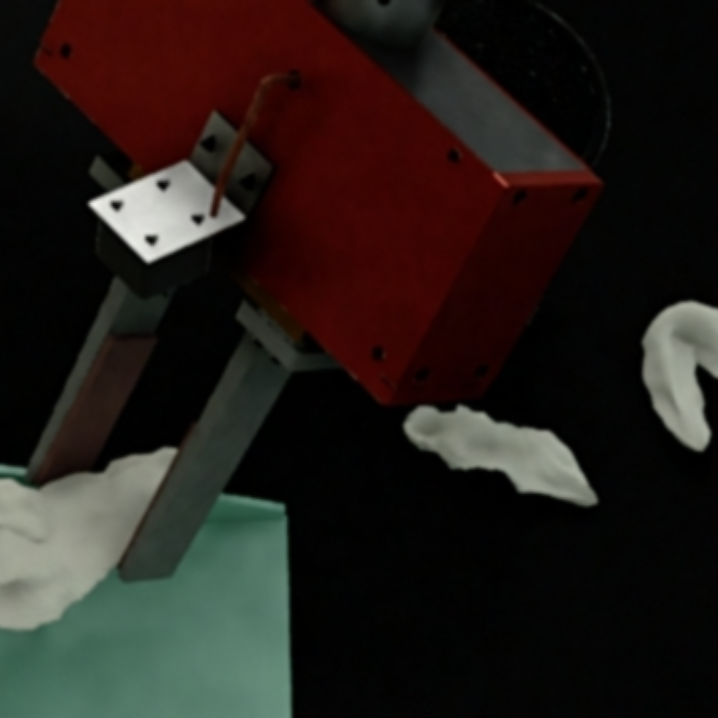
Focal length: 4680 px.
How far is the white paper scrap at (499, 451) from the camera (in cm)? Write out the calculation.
Physical size ~ 5.8 cm
Endpoints: (403, 423), (583, 476)
Apparent size = sqrt((583 - 403)**2 + (476 - 423)**2) = 188 px
Depth = focal length * physical size / apparent size = 4680 * 5.8 / 188 = 144.4 cm
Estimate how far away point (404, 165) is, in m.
1.25
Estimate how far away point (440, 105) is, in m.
1.25
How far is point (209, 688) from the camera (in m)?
1.38
